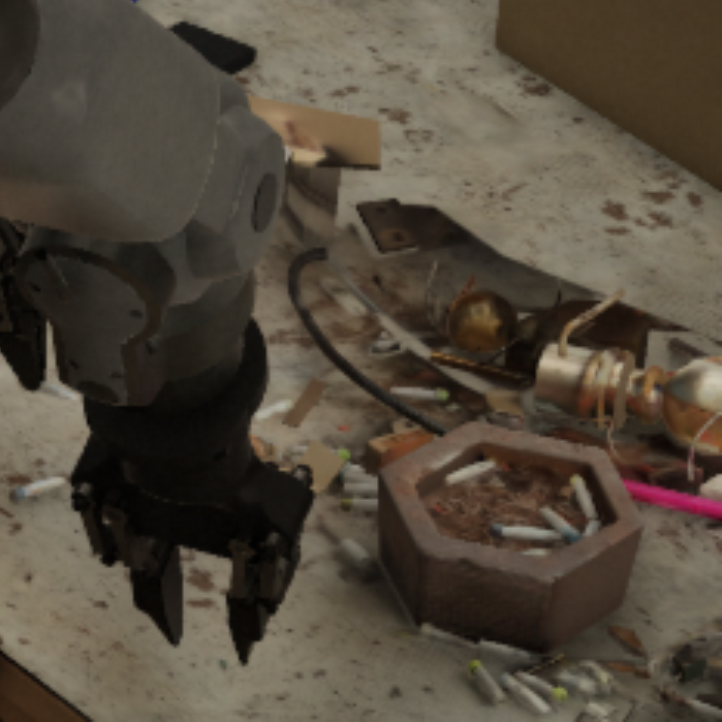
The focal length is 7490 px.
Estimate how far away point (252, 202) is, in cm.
271.1
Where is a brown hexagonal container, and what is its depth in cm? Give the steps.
Location: (472, 590)
Edges: (378, 510), (635, 564)
Span in the image = sqrt((635 - 378)^2 + (564 - 510)^2) = 263 px
Real span ≈ 11.3 cm
Distance from the camera = focal length * real span / span in the image = 7490 * 11.3 / 263 = 321.8 cm
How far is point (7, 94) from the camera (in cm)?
249.2
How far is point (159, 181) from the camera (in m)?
2.606
